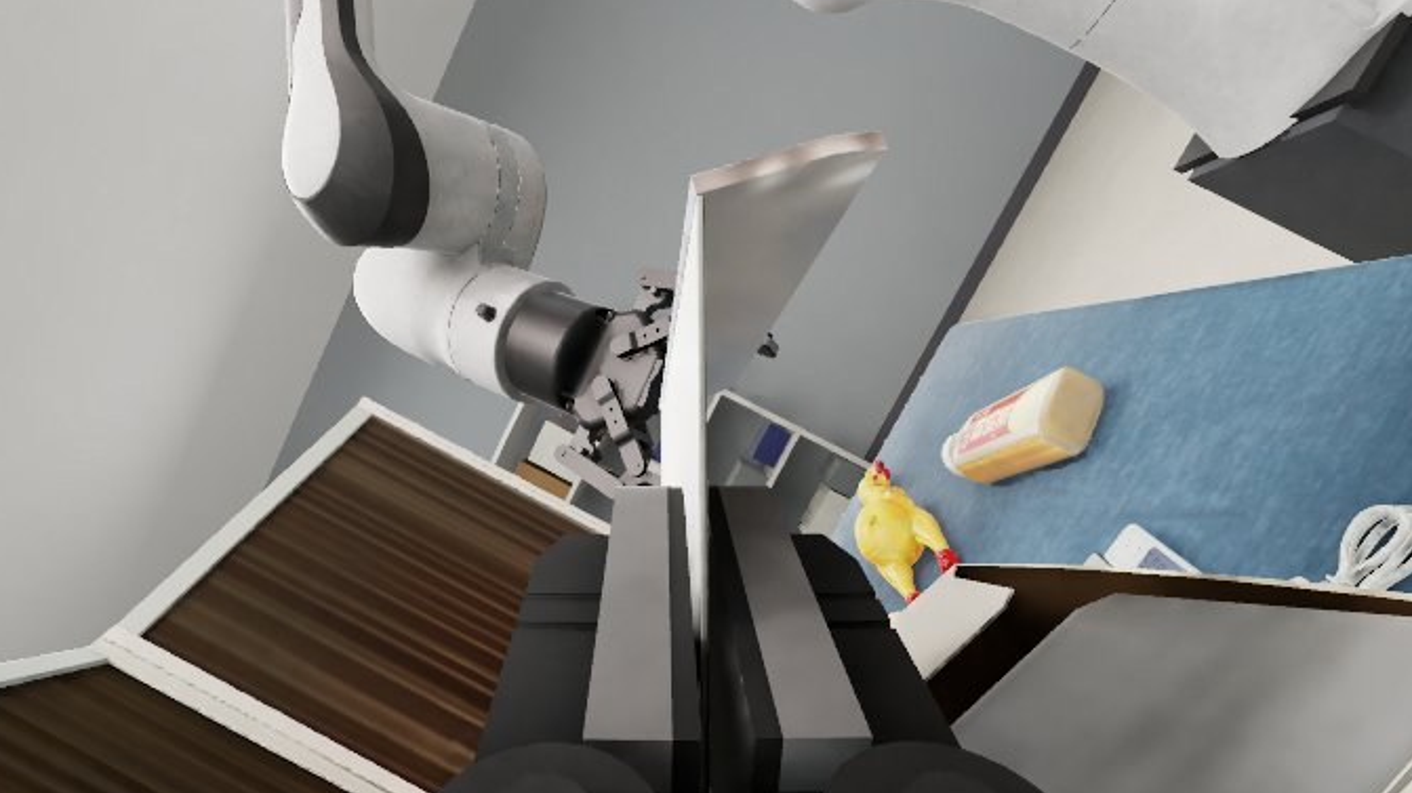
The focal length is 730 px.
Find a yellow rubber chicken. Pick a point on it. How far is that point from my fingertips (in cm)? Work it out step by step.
Where the fingertips would meet: at (693, 603), depth ~ 7.2 cm
Yellow rubber chicken: at (880, 524), depth ~ 70.7 cm
Ahead = object depth - fingertip depth = 70.7 - 7.2 = 63.5 cm
Right of the fingertips ~ 22.2 cm
Down from the fingertips ~ 4.6 cm
Total distance = sqrt(ahead**2 + right**2 + down**2) = sqrt(63.5**2 + 22.2**2 + 4.6**2) = 67.4 cm
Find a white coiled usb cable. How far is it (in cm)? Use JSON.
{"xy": [1402, 516], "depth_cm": 27.0}
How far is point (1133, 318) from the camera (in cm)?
54.9
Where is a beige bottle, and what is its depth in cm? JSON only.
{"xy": [1051, 407], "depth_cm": 52.2}
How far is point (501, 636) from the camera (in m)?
1.06
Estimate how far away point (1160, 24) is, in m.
0.47
